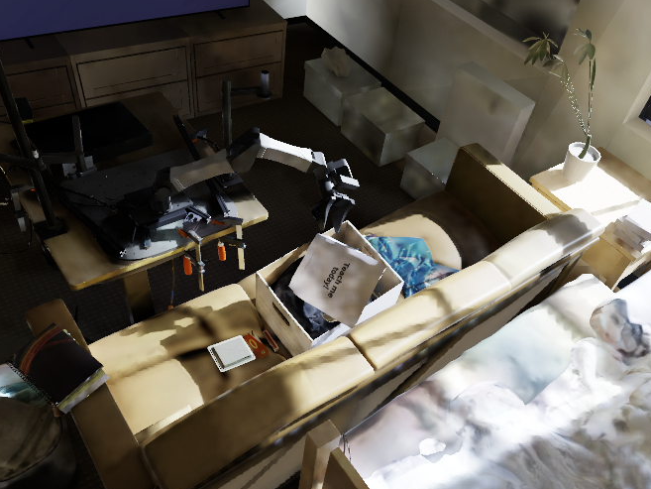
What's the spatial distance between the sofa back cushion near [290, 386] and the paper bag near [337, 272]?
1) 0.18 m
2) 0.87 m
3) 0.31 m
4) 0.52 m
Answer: 4) 0.52 m
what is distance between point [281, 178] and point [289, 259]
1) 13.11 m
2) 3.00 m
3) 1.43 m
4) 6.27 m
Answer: 3) 1.43 m
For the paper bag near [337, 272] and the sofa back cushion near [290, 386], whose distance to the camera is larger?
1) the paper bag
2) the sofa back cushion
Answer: 1) the paper bag
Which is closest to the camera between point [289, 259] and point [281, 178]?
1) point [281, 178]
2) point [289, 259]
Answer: 2) point [289, 259]
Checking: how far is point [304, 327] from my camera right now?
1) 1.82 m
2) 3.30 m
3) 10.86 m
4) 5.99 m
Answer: 1) 1.82 m
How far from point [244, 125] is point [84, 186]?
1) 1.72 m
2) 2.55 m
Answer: 1) 1.72 m
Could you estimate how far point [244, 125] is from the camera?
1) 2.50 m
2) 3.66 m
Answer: 2) 3.66 m
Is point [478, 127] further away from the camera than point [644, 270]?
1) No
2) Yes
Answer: 2) Yes
